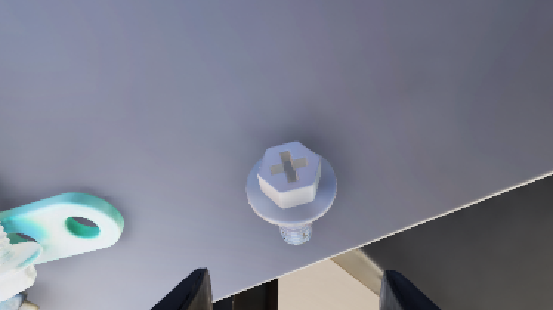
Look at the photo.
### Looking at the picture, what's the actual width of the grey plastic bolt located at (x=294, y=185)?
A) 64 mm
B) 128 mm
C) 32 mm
C) 32 mm

